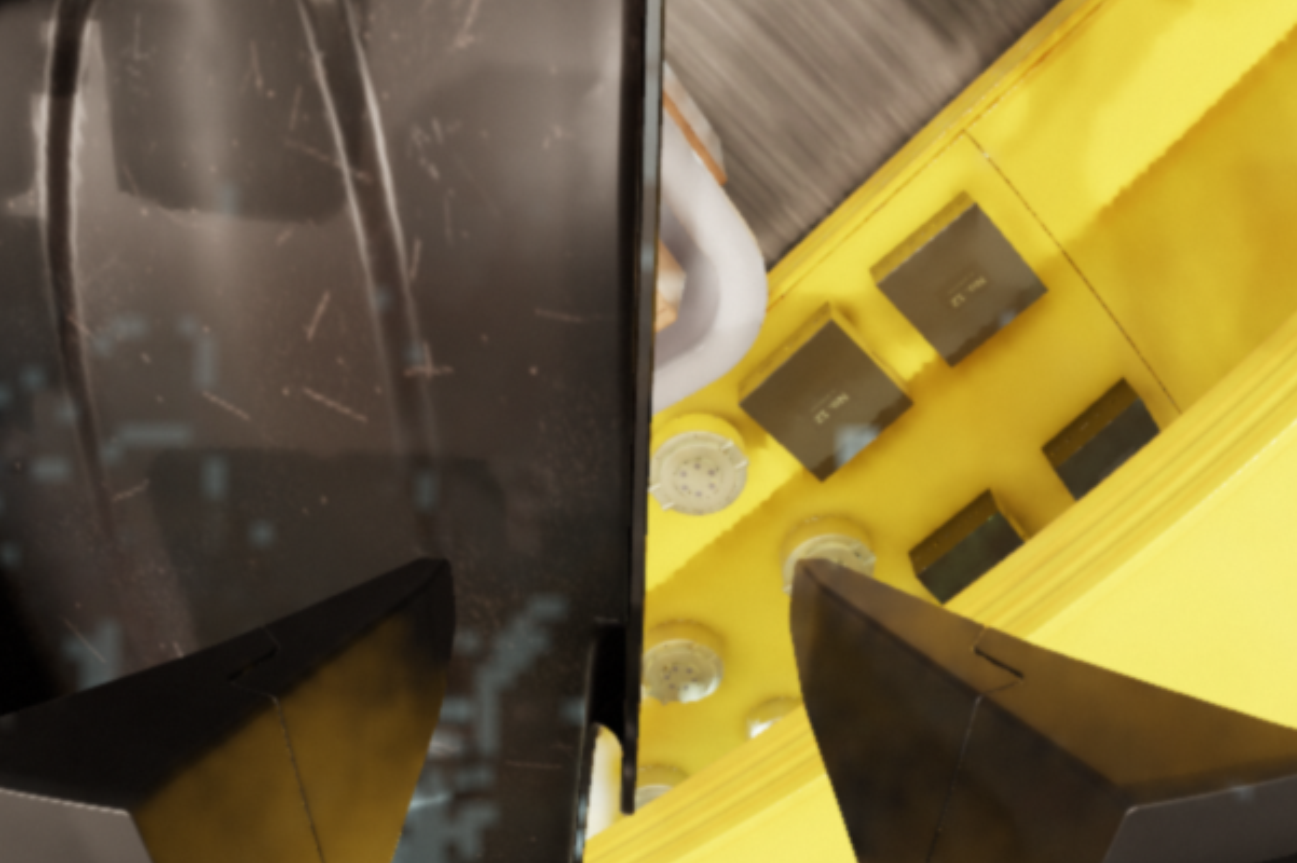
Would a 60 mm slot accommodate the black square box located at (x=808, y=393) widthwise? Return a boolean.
false

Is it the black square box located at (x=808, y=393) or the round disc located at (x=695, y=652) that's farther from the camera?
round disc

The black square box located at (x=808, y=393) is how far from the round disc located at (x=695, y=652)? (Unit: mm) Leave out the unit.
321

